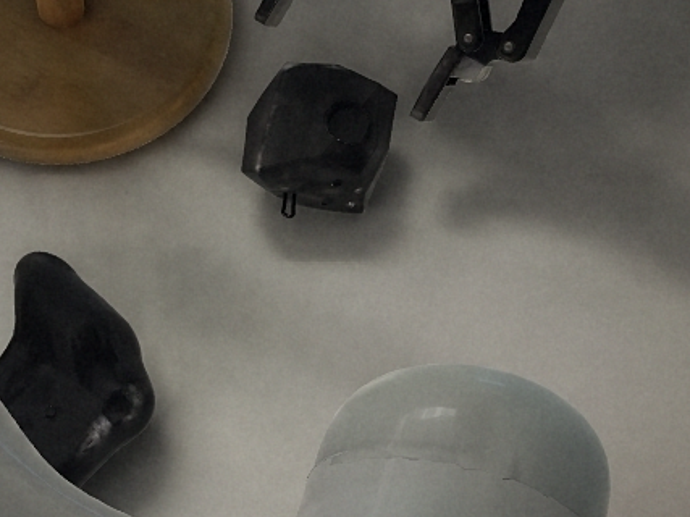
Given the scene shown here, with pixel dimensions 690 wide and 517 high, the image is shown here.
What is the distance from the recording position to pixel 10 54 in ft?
4.039

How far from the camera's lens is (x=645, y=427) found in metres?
1.164

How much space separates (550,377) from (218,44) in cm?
23.2

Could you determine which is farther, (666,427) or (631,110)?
(631,110)

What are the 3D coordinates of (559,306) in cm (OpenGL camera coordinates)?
(10.0, -2.2, -119.1)

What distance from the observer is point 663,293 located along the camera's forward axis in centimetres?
119.5

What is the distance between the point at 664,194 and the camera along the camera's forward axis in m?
1.219

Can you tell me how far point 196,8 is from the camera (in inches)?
49.00

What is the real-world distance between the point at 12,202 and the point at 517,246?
0.242 meters

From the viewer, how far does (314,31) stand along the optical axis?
1.257 metres

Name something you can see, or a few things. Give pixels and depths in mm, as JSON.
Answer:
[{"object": "wooden holder", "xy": [25, 68], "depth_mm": 1227}]

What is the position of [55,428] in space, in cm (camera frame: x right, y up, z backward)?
(-12.6, -7.4, -110.7)

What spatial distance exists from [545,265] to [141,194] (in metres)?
0.195

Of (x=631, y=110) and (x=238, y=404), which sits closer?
(x=238, y=404)

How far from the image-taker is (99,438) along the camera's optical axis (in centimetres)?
110.7

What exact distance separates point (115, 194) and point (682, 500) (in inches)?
11.95

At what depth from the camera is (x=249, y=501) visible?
1.143 m
